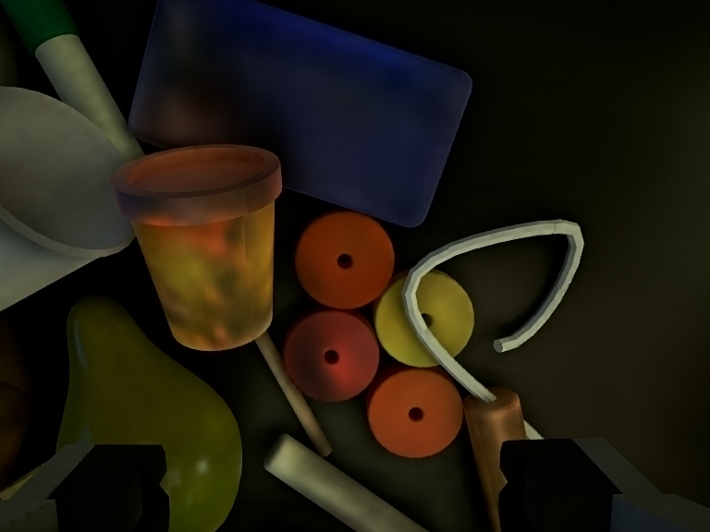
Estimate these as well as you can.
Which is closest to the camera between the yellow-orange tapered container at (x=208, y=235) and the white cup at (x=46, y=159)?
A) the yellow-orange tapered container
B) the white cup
A
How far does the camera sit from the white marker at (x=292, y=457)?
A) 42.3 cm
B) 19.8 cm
B
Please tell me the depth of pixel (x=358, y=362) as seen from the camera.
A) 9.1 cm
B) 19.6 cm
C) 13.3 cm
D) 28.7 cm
B
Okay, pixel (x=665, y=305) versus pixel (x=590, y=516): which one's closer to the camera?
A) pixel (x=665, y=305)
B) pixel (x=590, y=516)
B
